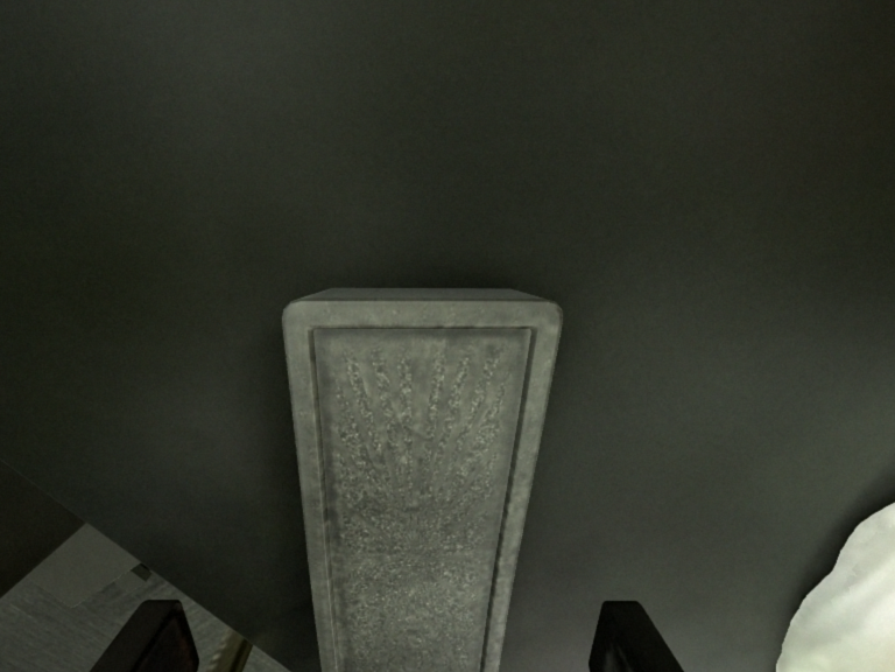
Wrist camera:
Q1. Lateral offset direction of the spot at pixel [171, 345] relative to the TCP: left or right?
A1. left

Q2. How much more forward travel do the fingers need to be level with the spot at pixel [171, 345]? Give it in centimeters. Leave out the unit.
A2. 2.8

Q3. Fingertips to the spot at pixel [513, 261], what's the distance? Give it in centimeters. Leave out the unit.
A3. 8.3

